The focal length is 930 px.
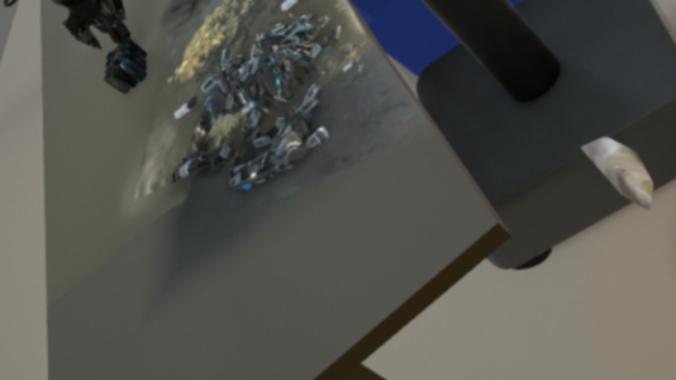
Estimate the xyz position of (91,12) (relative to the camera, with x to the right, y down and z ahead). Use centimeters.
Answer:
(-44.5, -32.1, 168.6)

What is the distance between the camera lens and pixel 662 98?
5.861 feet

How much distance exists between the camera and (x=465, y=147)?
2092mm

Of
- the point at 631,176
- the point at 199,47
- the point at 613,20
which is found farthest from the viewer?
the point at 613,20

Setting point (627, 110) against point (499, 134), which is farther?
point (499, 134)

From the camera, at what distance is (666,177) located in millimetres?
1908

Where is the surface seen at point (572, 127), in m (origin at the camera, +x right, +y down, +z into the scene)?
(0.483, -0.129, 1.904)

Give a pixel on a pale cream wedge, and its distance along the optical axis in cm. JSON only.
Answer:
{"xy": [622, 165], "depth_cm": 145.0}

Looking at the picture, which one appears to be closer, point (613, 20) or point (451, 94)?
point (613, 20)

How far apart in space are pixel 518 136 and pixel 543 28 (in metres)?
0.300

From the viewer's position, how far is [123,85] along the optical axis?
1.903 meters

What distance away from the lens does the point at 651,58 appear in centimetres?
186.0

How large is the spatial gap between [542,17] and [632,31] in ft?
0.882

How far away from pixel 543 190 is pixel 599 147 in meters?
0.411

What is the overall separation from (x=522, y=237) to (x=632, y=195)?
59.9 cm

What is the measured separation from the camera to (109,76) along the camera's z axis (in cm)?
188.2

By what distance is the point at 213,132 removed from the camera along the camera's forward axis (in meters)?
1.569

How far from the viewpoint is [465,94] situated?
2.193 m
